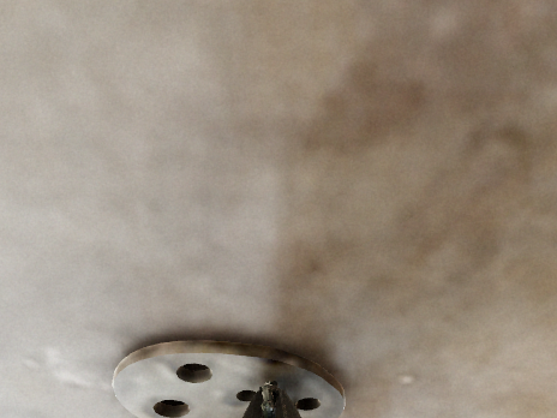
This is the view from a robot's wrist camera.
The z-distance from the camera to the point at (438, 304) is 3 inches.
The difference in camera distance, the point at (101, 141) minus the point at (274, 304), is -1 inch.
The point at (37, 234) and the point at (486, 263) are 3 inches apart.
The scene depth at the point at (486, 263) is 3 inches.
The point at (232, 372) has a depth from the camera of 3 inches.
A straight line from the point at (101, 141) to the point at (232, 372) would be 2 inches long.
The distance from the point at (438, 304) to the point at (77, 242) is 3 inches.
